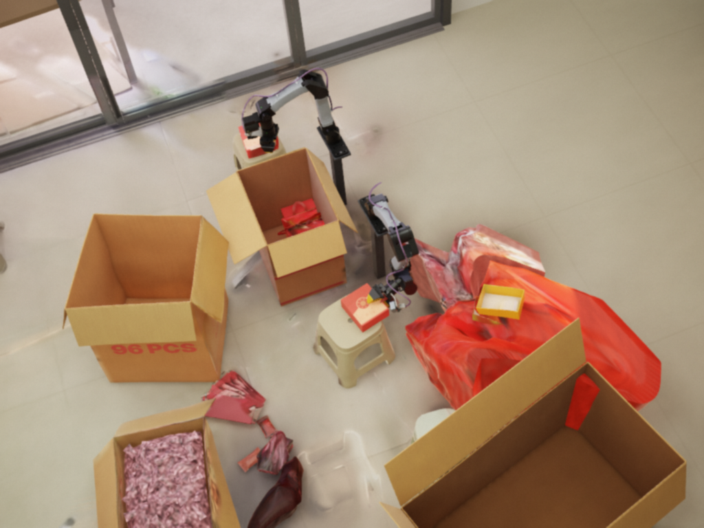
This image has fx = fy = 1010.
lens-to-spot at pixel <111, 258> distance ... 15 feet
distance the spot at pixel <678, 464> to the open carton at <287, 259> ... 6 feet
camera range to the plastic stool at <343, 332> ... 14 feet
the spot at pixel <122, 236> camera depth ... 14 feet
